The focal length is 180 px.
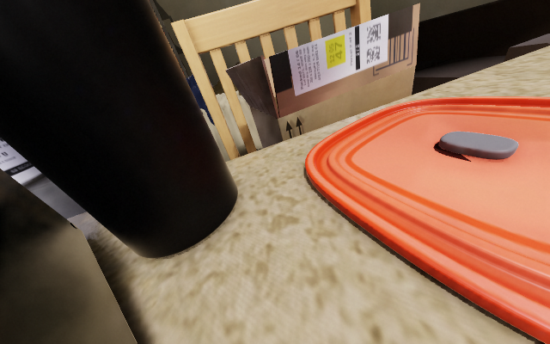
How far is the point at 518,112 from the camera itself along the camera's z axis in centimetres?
11.5

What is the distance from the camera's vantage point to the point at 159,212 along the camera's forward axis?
8.1cm

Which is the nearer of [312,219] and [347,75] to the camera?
[312,219]

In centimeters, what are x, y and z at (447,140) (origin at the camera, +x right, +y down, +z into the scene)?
(10.1, -1.8, 10.3)

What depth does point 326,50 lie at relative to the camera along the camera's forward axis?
21.7cm

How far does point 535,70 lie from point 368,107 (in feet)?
0.493

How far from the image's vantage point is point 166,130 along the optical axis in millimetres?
75

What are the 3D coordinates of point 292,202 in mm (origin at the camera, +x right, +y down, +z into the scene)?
(11, 19, 107)

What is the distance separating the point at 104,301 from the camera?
69mm

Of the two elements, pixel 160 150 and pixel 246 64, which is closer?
pixel 160 150

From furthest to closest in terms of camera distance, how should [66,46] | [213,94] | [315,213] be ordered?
[213,94] > [315,213] > [66,46]

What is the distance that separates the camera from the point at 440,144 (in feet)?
0.350

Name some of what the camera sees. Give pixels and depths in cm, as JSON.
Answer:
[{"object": "chair", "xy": [213, 31], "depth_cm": 39.5}]

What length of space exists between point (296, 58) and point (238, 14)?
307 millimetres

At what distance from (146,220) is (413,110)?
21.1 centimetres

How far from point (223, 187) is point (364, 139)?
4.48 inches

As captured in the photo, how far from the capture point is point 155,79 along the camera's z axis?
0.070 metres

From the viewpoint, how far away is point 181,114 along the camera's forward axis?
0.081 metres
